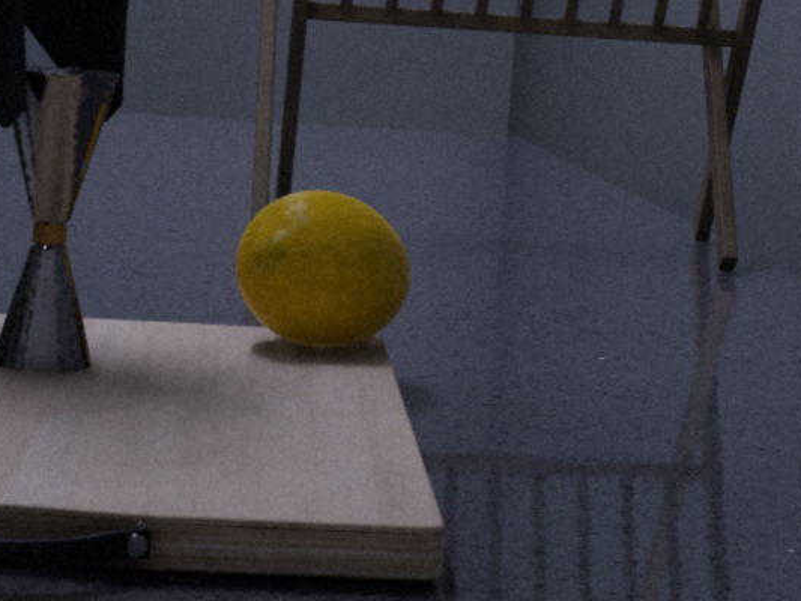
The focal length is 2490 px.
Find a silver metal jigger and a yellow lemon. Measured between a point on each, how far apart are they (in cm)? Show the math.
Silver metal jigger: at (54, 320), depth ≈ 95.1 cm
Yellow lemon: at (340, 259), depth ≈ 101.9 cm
Offset in the image plane ≈ 10.5 cm
Depth offset = 101.9 - 95.1 = 6.8 cm
Total distance = √(offset in the image plane² + depth offset²) = √(10.5² + 6.8²) = 12.5 cm
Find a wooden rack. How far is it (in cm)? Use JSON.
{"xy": [705, 32], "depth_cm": 167.5}
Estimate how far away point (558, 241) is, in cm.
171.5
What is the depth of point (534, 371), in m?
1.15
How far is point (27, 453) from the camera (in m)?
0.80
